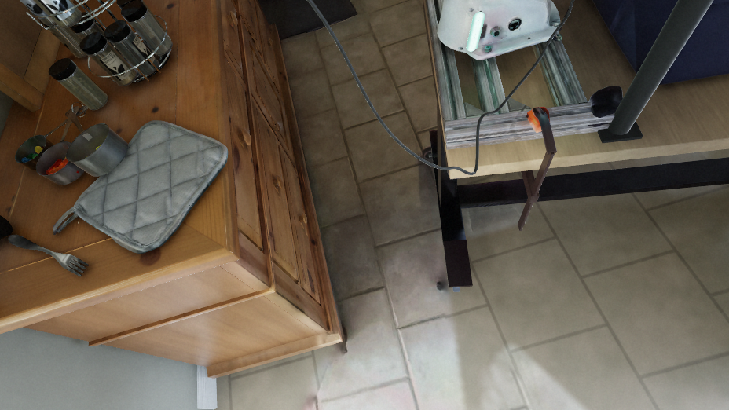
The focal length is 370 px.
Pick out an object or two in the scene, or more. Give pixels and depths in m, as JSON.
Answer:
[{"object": "grey pot holder", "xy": [153, 213], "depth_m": 0.554}, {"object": "silver spice stand", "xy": [59, 13], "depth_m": 0.586}, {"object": "large steel measuring cup", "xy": [108, 154], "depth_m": 0.604}, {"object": "fork", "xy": [23, 243], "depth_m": 0.586}]

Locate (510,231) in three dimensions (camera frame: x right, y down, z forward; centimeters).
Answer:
(52.4, 9.5, 136.8)

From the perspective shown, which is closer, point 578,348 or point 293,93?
point 578,348

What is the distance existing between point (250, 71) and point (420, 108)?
81.2cm

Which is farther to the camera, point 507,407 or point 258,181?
point 507,407

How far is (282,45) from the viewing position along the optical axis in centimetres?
215.3

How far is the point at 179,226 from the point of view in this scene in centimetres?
54.8

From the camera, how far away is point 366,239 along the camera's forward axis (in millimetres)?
1453

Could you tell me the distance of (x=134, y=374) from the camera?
0.948 meters

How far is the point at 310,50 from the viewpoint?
6.827ft

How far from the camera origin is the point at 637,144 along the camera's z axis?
63.2 centimetres

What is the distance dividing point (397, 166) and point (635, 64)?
97.2 centimetres

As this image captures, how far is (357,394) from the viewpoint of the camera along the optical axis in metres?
1.189

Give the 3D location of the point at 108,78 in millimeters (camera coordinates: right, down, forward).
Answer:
(-539, -265, 773)

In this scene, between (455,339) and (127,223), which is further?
(455,339)

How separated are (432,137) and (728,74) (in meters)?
0.903

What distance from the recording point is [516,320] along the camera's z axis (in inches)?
47.92

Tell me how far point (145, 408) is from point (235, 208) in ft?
2.423
